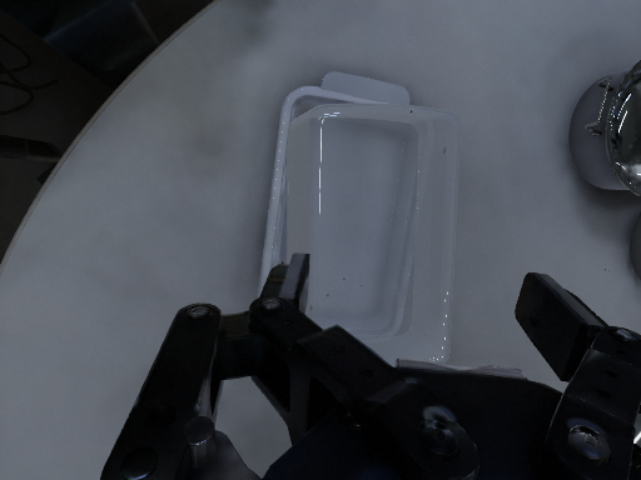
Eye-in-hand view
- Where does the small short pot at column 595, row 99 sit laterally compared with the fingertips? Use inches. Format: JSON Use signs: + is right.
- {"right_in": 5.8}
- Which way and how far, on each of its three axes, should the hand travel to reach point column 23, row 434? Use inches. Format: JSON Count right and down and forward as positive.
- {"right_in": -9.0, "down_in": 5.3, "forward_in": 0.8}
- Would you say point column 625, row 254 is left or right of the gripper? Format: JSON
- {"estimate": "right"}
